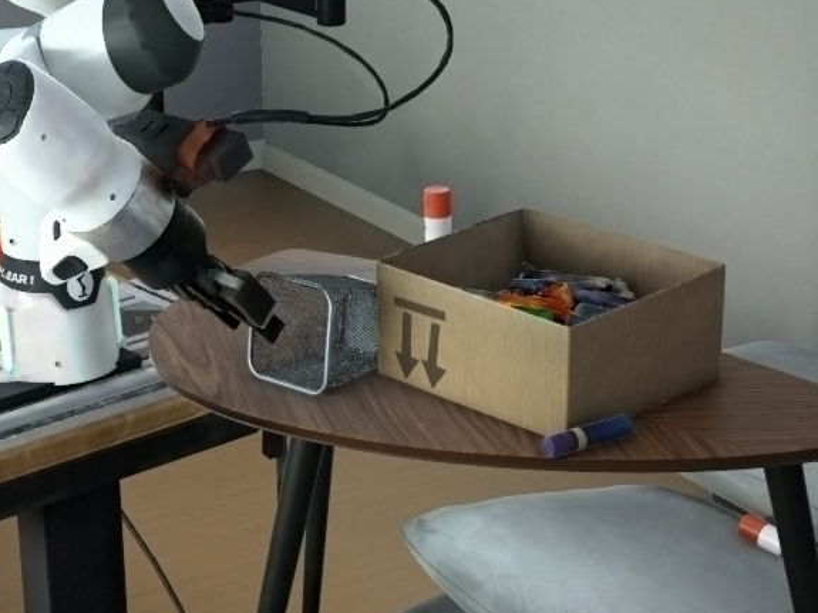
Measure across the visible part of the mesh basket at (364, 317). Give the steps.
Actual size ≈ 11.3 cm
Edge pixels: (310, 395), (318, 274)
Apparent size = √((318 - 310)² + (395 - 274)²) = 121 px
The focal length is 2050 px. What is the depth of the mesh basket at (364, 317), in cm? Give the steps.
Depth = focal length × actual size / apparent size = 2050 × 11.3 / 121 = 191.4 cm
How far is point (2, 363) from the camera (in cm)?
231.5
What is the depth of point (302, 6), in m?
2.50
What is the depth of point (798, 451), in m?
1.63
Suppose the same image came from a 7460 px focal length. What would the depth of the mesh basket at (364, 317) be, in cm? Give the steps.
Depth = focal length × actual size / apparent size = 7460 × 11.3 / 121 = 696.7 cm
